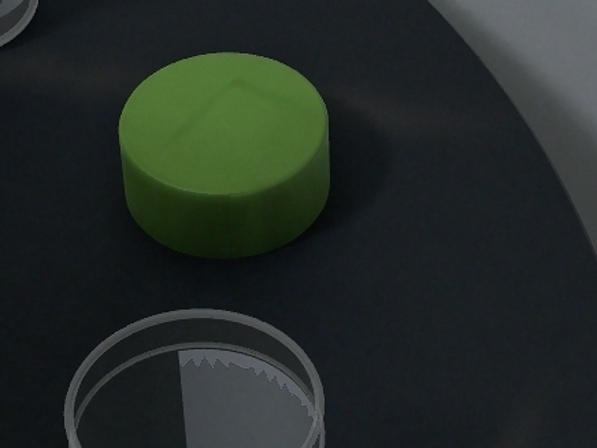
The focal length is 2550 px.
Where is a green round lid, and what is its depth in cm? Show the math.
Position in the image: (184, 159)
Endpoints: (122, 159), (328, 153)
Size in the image = √((328 − 122)² + (159 − 153)²) = 206 px
Real size ≈ 4.8 cm
Distance from the camera = focal length × real size ÷ size in the image = 2550 × 4.8 ÷ 206 = 59.4 cm
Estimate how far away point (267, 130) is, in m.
0.597
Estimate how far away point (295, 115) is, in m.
0.601
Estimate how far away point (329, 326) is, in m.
0.584
